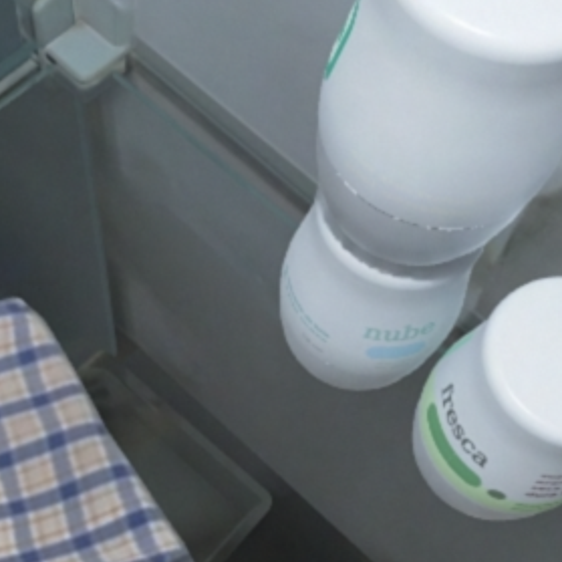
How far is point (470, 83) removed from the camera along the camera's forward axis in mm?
172

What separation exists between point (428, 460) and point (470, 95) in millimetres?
130

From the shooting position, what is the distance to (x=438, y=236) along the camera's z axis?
210mm

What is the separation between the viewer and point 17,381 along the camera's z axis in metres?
0.289

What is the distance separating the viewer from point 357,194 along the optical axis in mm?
207

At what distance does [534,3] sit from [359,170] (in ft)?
0.161

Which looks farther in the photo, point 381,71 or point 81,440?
point 81,440

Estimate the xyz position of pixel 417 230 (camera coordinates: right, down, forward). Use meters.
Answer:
(0.030, -0.011, 0.208)

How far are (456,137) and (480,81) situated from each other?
0.047ft

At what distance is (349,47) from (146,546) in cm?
15.7

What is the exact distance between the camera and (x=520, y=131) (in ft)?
0.598

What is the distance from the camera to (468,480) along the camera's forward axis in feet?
0.839

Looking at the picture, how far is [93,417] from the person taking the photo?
11.24 inches

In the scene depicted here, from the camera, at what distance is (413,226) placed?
20.7 cm

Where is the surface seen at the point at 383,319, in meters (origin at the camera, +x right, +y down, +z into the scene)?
(0.027, 0.011, 0.253)

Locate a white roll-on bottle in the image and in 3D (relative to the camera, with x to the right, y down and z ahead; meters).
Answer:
(510, 419), at (0.055, 0.034, 0.227)

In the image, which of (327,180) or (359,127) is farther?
(327,180)

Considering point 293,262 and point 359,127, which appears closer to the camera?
point 359,127
